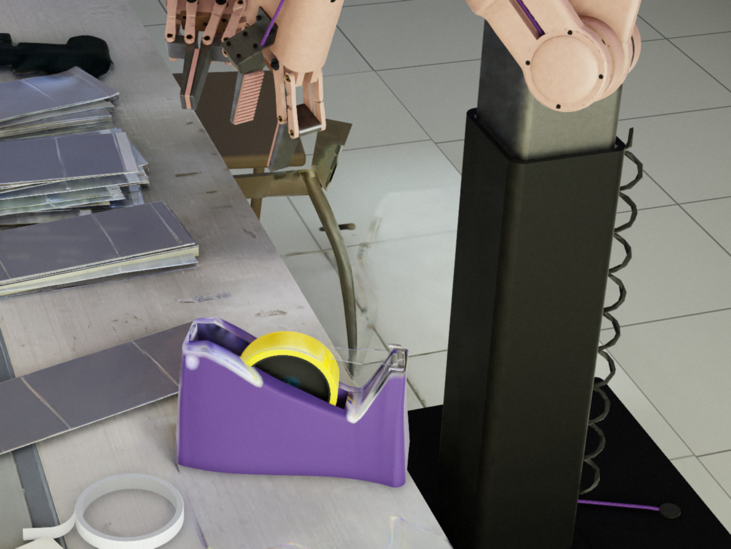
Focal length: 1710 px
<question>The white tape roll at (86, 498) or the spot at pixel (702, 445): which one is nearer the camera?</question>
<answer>The white tape roll at (86, 498).</answer>
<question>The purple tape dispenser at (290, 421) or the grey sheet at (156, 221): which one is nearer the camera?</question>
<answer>The purple tape dispenser.</answer>
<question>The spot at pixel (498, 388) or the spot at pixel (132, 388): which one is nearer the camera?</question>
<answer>The spot at pixel (132, 388).</answer>
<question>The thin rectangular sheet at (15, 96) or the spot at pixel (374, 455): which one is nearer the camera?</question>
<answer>The spot at pixel (374, 455).</answer>
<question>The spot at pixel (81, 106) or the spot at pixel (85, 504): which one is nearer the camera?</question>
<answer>The spot at pixel (85, 504).</answer>
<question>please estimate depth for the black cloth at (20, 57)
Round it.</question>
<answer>~2.2 meters.</answer>
